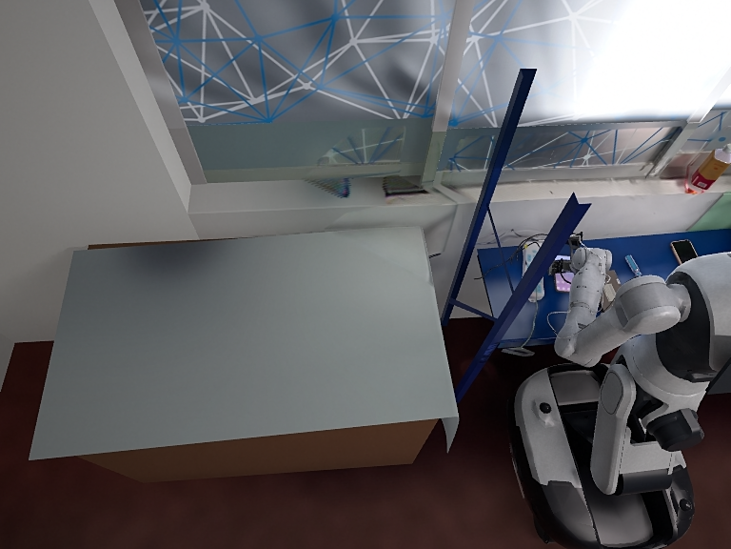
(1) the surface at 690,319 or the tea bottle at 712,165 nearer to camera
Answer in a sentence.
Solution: When the surface at 690,319 and the tea bottle at 712,165 are compared by distance to the camera, the closer is the surface at 690,319.
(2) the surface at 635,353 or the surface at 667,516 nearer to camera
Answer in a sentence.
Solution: When the surface at 635,353 and the surface at 667,516 are compared by distance to the camera, the closer is the surface at 635,353.
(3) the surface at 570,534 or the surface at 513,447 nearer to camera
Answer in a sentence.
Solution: When the surface at 570,534 and the surface at 513,447 are compared by distance to the camera, the closer is the surface at 570,534.
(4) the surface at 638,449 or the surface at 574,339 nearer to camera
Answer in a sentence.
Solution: When the surface at 638,449 and the surface at 574,339 are compared by distance to the camera, the closer is the surface at 574,339.
